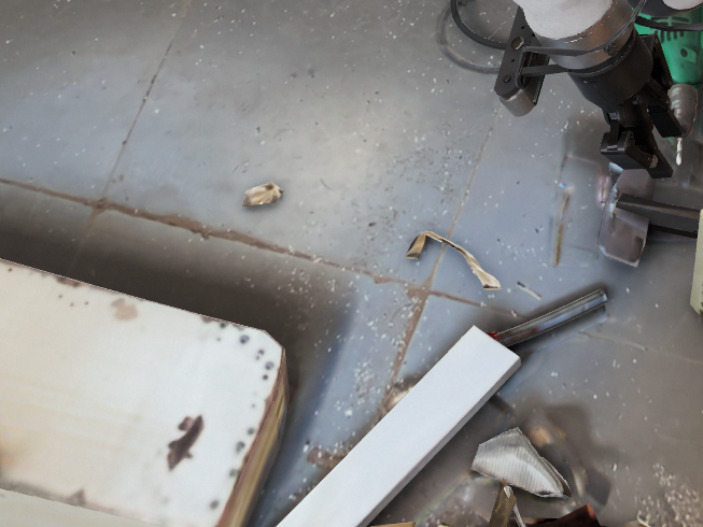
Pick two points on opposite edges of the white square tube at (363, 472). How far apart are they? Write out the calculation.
Physical size ~ 6.0 cm
Edges: (346, 455), (391, 499)
Size in the image = sqrt((391 - 346)**2 + (499 - 455)**2) = 63 px
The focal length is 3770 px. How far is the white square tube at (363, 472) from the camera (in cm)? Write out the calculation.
Depth = focal length * physical size / size in the image = 3770 * 6.0 / 63 = 359.0 cm
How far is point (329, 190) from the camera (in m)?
3.718
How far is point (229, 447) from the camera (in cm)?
345.1
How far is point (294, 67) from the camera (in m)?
3.792
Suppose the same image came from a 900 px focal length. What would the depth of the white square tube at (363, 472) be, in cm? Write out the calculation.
Depth = focal length * physical size / size in the image = 900 * 6.0 / 63 = 85.7 cm
